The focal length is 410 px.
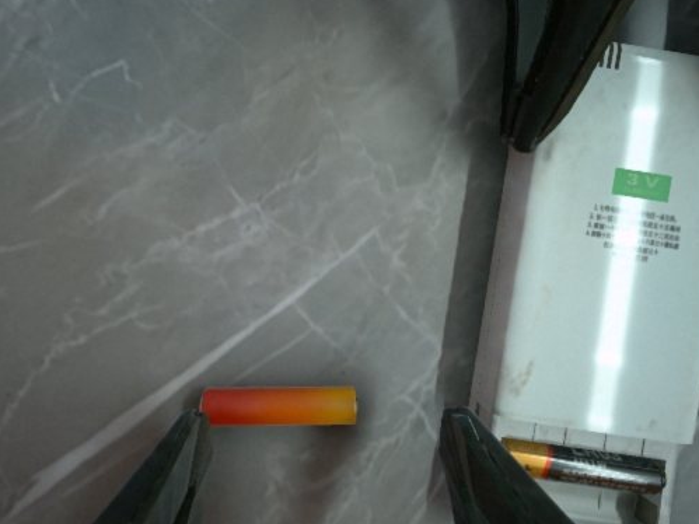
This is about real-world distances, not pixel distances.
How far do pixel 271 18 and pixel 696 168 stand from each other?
120mm

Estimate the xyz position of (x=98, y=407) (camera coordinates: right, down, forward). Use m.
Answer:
(-0.072, 0.042, 0.113)

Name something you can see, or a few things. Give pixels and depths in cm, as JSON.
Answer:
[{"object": "black battery", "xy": [584, 463], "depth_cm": 11.6}, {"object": "red orange battery", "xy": [324, 404], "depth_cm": 11.2}]

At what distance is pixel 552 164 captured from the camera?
0.364ft

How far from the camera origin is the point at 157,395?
11.5cm

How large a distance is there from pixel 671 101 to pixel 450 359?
88 millimetres

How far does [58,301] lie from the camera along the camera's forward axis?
11.0 centimetres

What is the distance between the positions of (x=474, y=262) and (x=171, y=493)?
3.81 inches

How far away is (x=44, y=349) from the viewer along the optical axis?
110 millimetres

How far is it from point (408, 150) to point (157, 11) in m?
0.082

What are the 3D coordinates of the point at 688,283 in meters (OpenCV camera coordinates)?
(0.087, 0.006, 0.116)

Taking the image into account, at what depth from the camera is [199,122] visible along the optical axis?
0.114m

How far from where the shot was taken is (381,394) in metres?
0.123

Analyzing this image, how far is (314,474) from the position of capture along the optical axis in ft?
0.398

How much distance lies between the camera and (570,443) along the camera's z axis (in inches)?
4.63
